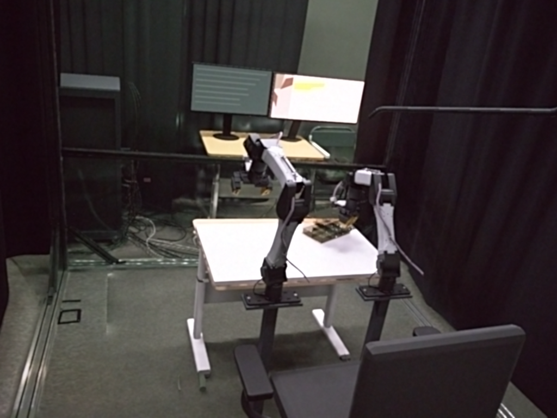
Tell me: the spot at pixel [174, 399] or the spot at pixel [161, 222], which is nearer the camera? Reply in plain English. The spot at pixel [174, 399], I think.
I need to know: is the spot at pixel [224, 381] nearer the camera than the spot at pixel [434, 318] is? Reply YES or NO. YES
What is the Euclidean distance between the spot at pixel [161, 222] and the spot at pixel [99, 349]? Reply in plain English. Around 1.46 meters.
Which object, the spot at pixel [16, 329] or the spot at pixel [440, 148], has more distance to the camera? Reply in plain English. The spot at pixel [440, 148] is further.
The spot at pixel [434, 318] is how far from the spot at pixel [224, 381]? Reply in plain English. ~1.37 meters
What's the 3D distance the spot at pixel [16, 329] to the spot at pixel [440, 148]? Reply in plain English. Around 2.60 meters.
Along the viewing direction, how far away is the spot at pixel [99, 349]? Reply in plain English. The camera is 2.28 meters from the spot at pixel [99, 349].
